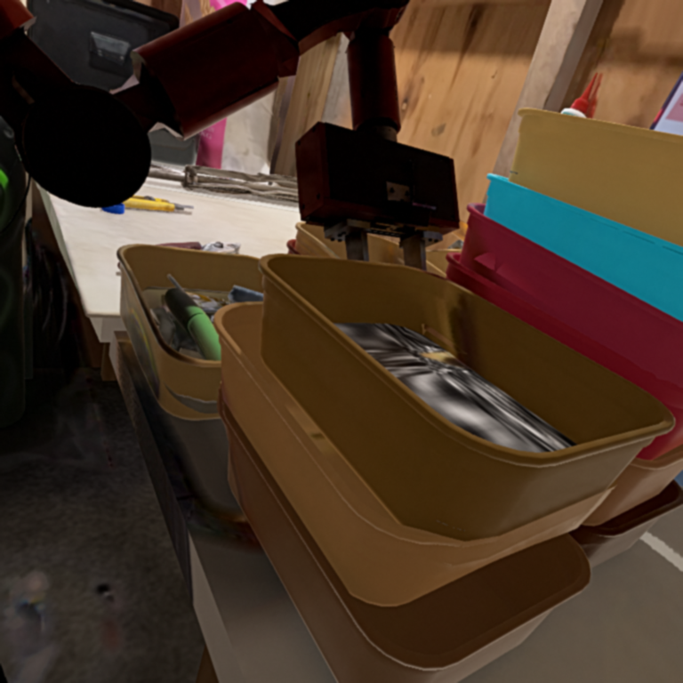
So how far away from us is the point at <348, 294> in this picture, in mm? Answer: 362
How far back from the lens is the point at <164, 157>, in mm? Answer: 1280
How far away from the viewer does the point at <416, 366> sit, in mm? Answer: 334
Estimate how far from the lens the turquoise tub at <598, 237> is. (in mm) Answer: 301
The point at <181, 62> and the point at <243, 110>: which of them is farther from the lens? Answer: point at <243, 110>
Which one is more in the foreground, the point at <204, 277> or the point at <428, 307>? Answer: point at <428, 307>
